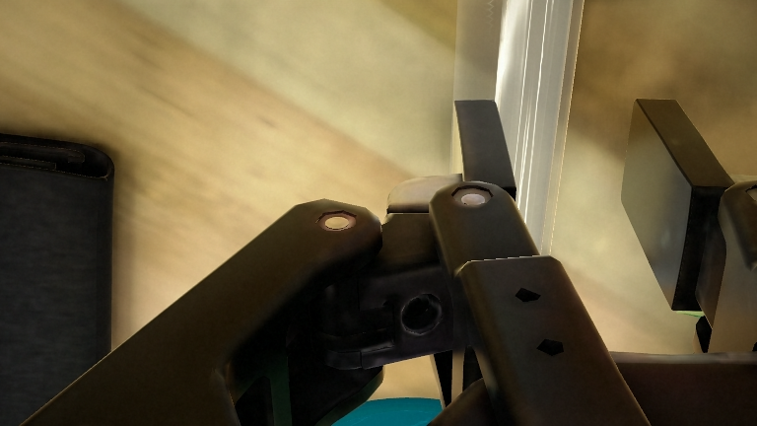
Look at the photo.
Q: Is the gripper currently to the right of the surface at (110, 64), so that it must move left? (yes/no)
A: Yes
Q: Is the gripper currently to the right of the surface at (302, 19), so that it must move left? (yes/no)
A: Yes
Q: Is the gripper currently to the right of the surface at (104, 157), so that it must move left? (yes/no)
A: Yes
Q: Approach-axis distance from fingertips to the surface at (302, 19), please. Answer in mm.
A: About 6 millimeters
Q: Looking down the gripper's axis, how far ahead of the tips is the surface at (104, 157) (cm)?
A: About 0.5 centimeters
